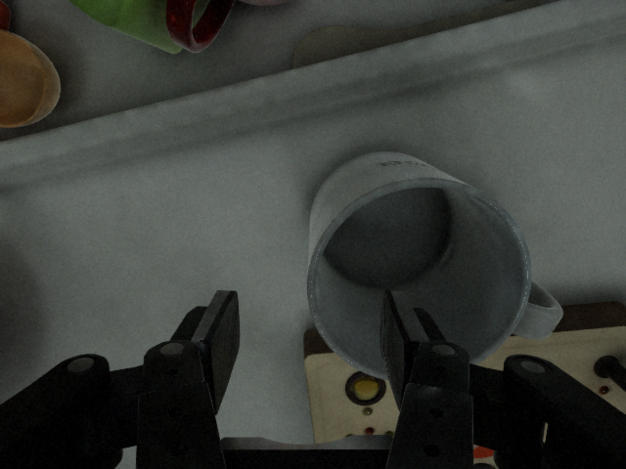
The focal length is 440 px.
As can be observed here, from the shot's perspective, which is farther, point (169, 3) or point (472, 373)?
point (169, 3)

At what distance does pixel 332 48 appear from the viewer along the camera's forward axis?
230mm

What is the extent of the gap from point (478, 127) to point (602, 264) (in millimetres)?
114

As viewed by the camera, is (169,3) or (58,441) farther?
(169,3)

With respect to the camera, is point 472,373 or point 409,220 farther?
point 409,220

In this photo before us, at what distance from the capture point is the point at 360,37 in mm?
228

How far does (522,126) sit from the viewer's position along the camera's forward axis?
0.239 meters

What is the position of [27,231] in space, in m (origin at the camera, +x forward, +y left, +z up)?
(0.257, 0.167, 0.002)

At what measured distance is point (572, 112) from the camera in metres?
0.237

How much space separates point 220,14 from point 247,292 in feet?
0.499

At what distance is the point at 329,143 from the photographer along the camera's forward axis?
0.793 ft

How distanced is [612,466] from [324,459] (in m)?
0.047

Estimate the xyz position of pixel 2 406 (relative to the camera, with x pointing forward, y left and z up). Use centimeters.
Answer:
(8.3, 5.9, -3.3)

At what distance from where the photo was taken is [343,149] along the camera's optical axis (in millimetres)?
243

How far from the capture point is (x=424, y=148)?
0.795 feet

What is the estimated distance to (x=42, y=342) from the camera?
0.277 meters

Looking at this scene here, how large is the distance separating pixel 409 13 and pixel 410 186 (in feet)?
0.414

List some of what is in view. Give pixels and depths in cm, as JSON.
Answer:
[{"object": "red mug", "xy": [189, 37], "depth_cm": 17.7}]
